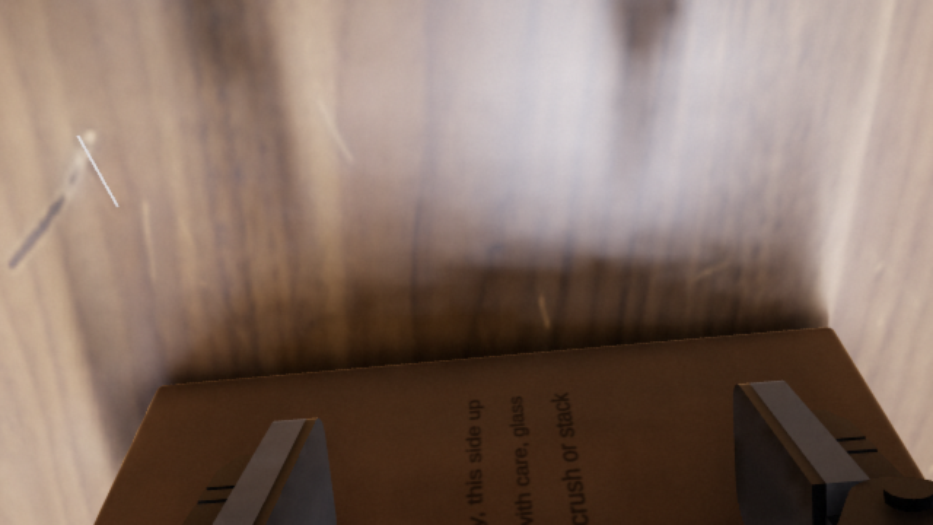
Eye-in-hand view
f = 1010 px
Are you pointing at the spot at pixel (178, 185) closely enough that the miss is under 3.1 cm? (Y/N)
N

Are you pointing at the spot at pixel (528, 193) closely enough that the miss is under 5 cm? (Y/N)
Y

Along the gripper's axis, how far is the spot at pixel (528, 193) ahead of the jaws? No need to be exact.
Approximately 6 cm

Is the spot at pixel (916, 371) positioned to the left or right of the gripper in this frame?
Right

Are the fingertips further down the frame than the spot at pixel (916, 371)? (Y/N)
Y

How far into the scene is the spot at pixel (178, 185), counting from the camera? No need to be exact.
Approximately 21 cm

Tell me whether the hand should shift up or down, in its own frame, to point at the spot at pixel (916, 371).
Down

